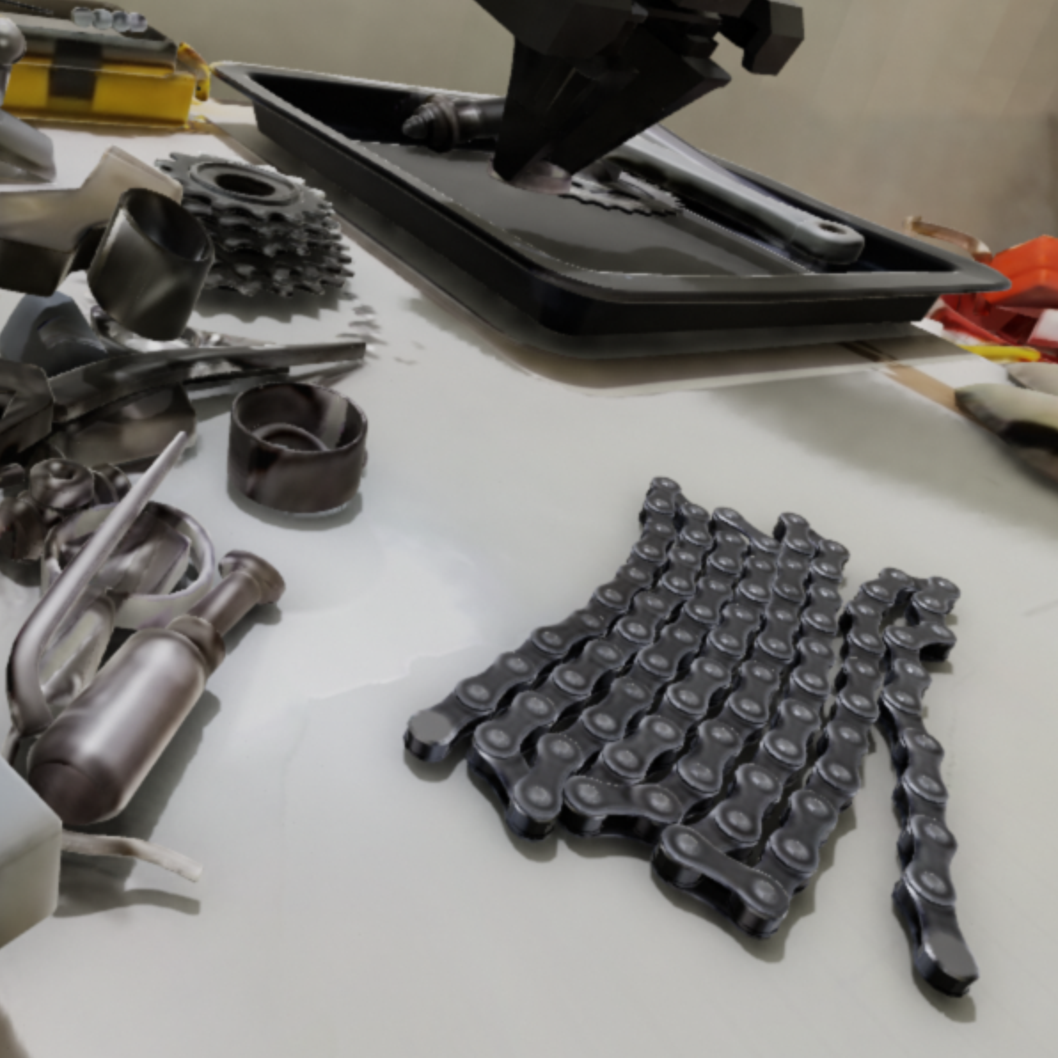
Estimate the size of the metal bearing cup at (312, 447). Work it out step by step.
Physical size ~ 3.2 cm
Endpoints: (227, 447), (365, 447)
Size in pixels = 365 - 227 = 138 px
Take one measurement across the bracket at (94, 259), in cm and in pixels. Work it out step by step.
Physical size ~ 4.7 cm
Endpoints: (14, 291), (198, 220)
Size in pixels = sqrt((198 - 14)**2 + (291 - 220)**2) = 197 px
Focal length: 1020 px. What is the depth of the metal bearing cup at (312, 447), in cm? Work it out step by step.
Distance = focal length * physical size / size in pixels = 1020 * 3.2 / 138 = 23.7 cm
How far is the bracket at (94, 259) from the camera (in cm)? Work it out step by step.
Distance = focal length * physical size / size in pixels = 1020 * 4.7 / 197 = 24.3 cm
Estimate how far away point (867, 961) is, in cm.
16.0
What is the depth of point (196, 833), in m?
0.154
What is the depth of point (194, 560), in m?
0.206
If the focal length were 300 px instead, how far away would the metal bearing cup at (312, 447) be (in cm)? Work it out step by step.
Distance = focal length * physical size / size in pixels = 300 * 3.2 / 138 = 7.0 cm
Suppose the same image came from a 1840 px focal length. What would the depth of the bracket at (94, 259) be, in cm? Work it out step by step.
Distance = focal length * physical size / size in pixels = 1840 * 4.7 / 197 = 43.9 cm
